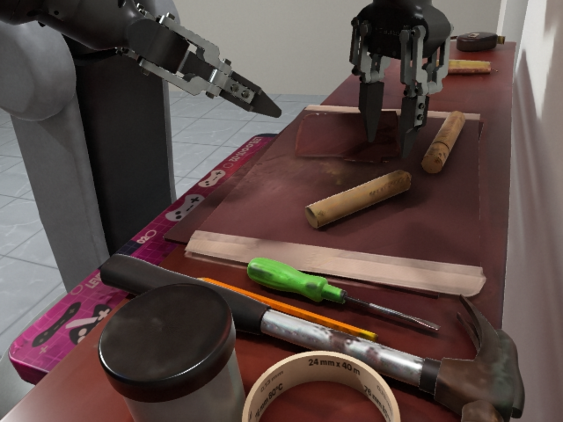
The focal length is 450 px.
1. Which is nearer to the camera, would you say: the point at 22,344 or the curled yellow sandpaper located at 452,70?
point at 22,344
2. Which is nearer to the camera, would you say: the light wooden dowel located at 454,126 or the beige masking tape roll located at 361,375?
beige masking tape roll
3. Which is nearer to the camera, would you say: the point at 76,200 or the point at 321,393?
point at 321,393
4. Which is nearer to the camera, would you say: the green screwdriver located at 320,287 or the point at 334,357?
point at 334,357
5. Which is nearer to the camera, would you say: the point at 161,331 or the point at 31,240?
point at 161,331
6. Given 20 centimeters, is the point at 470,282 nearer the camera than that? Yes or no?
no
